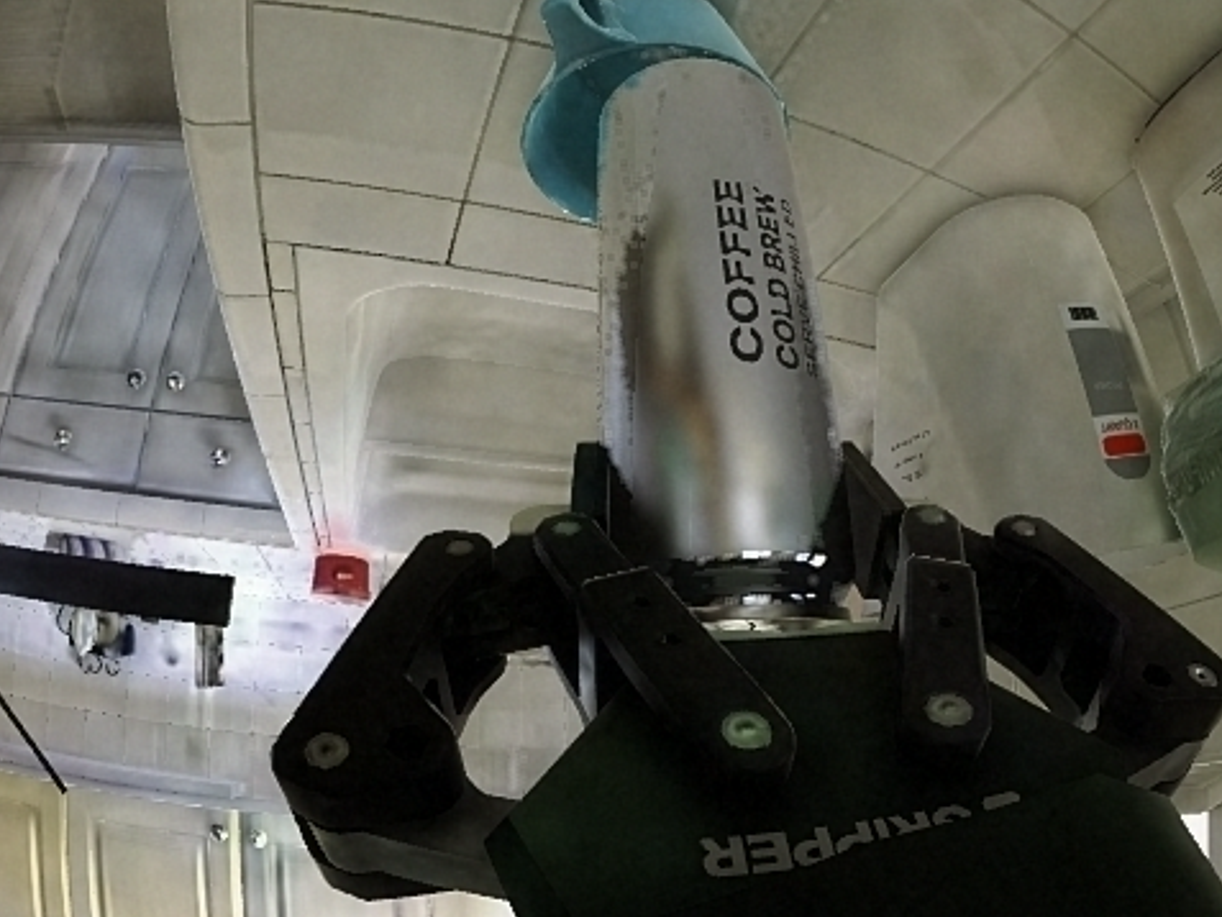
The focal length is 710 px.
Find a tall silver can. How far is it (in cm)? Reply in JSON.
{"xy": [723, 201], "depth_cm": 15.8}
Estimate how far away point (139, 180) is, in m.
1.141
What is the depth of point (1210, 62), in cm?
22.6
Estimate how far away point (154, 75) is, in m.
1.105
